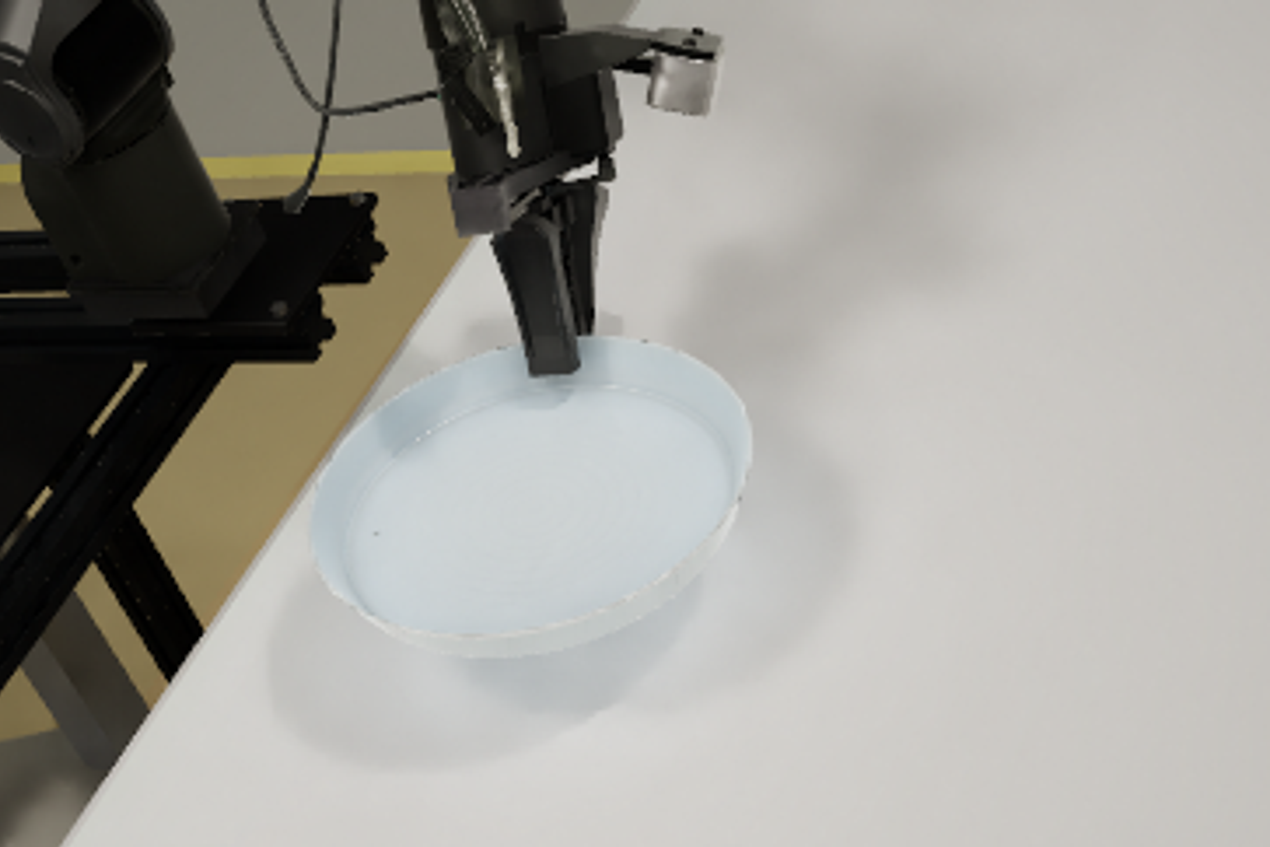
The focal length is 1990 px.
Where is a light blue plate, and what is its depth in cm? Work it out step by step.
Location: (533, 488)
Opposite edges: (315, 570), (751, 424)
Apparent size = sqrt((751 - 315)**2 + (570 - 424)**2) = 460 px
Actual size ~ 18.0 cm
Depth = focal length * actual size / apparent size = 1990 * 18.0 / 460 = 77.9 cm
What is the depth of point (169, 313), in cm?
110.3
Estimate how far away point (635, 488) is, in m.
0.786
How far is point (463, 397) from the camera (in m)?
0.853
